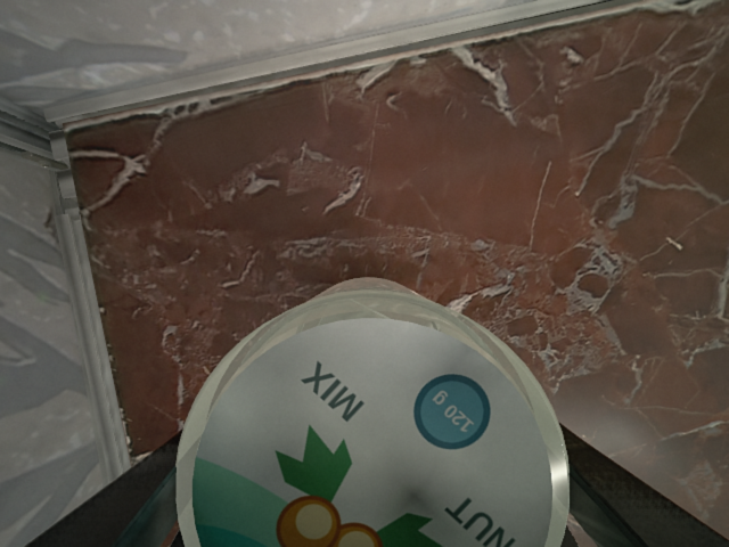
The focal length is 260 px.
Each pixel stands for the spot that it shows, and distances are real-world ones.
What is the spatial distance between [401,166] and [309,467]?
0.172 metres

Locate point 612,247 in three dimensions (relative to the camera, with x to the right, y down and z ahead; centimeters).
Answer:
(16.6, -1.7, 17.6)

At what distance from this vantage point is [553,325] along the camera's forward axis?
0.178 metres

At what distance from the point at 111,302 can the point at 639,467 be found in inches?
15.02

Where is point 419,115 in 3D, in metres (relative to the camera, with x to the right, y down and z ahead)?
(0.037, -0.106, 0.177)

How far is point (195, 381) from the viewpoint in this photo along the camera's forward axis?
0.185 metres

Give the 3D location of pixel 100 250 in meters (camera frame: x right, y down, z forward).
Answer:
(-0.186, -0.016, 0.185)

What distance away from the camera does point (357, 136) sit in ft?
0.585

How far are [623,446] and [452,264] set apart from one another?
0.552 feet

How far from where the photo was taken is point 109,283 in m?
0.185

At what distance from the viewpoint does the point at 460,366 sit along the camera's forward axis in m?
0.051

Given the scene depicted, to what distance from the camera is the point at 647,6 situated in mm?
171

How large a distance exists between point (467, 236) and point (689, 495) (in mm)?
230

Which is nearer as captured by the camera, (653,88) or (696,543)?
(696,543)

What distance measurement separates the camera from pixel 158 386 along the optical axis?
186 millimetres

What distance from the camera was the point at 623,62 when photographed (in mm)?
172

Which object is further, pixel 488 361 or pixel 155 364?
pixel 155 364

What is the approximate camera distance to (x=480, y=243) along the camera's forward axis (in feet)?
0.584

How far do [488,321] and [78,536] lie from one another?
18.9cm

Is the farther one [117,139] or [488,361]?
[117,139]

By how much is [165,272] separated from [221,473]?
17.7 centimetres
